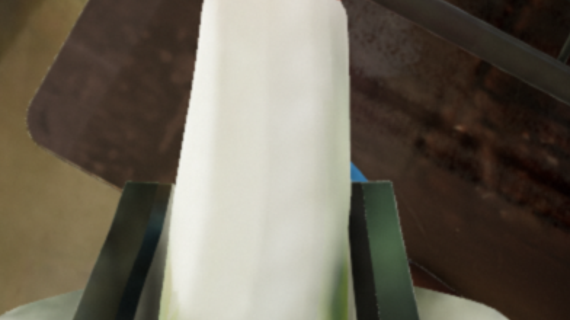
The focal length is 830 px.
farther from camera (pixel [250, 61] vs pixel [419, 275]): pixel [419, 275]
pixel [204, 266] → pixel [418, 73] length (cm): 45.9
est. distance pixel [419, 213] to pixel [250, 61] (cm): 44.8
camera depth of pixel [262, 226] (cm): 10.0
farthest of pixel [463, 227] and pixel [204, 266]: pixel [463, 227]
